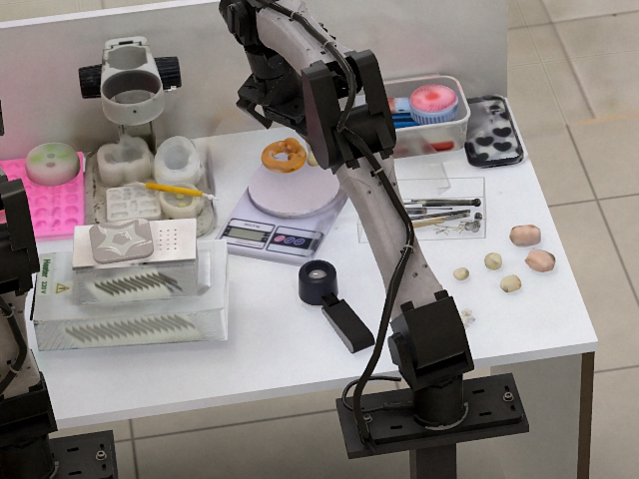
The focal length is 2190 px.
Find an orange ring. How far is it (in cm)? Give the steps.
Pixel: (292, 150)
Edges: (263, 163), (305, 149)
Span in pixels = √((305 − 263)² + (163 − 149)²) = 44 px
True span ≈ 6.2 cm
Distance = focal length × true span / span in pixels = 2190 × 6.2 / 44 = 308.6 cm
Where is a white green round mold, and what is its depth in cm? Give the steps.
Pixel: (46, 170)
Edges: (25, 164), (80, 164)
Span in pixels = 80 − 25 = 55 px
True span ≈ 7.7 cm
Distance = focal length × true span / span in pixels = 2190 × 7.7 / 55 = 306.6 cm
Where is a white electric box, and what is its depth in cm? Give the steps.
Pixel: (163, 289)
Edges: (34, 289), (228, 278)
Span in pixels = √((228 − 34)² + (289 − 278)²) = 194 px
True span ≈ 24.8 cm
Distance = focal length × true span / span in pixels = 2190 × 24.8 / 194 = 280.0 cm
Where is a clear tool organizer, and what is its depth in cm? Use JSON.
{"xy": [466, 191], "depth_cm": 302.0}
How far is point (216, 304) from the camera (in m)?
2.771
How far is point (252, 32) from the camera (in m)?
2.796
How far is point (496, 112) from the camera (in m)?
3.171
